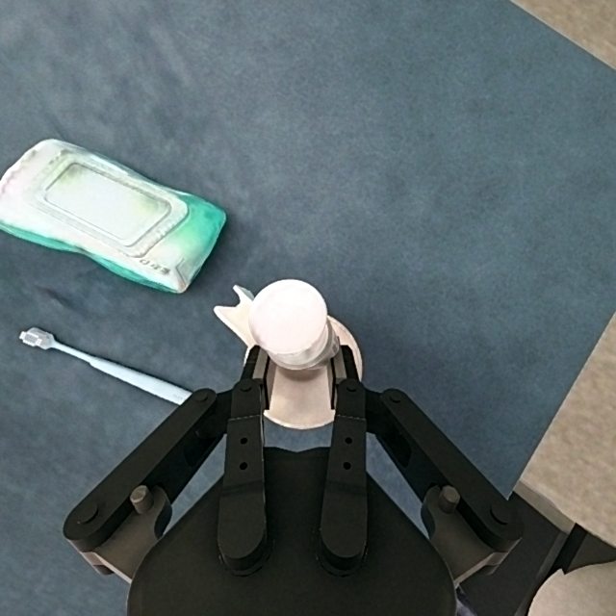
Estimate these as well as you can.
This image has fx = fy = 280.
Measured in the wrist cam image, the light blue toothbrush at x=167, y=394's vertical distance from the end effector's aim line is 10.4 centimeters down.
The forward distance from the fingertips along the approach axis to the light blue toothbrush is 6.8 centimeters.
